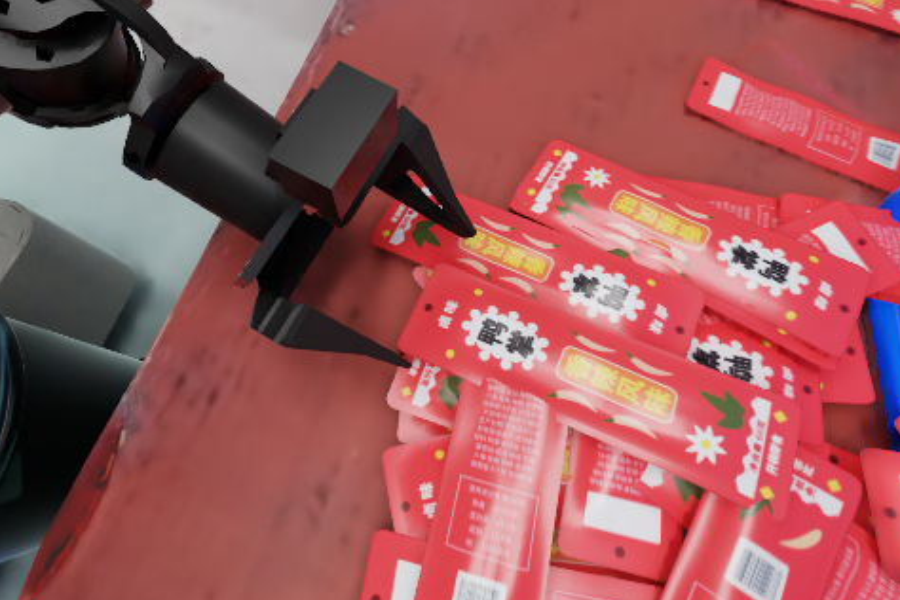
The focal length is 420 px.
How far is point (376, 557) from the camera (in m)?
0.25
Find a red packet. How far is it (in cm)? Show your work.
Location: (650, 418)
Edges: (589, 436), (633, 338)
Apparent size = sqrt((633 - 589)^2 + (436 - 338)^2) = 107 px
Real size ≈ 6.7 cm
Depth = focal length * real size / apparent size = 420 * 6.7 / 107 = 26.3 cm
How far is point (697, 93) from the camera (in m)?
0.38
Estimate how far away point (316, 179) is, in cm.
12.7
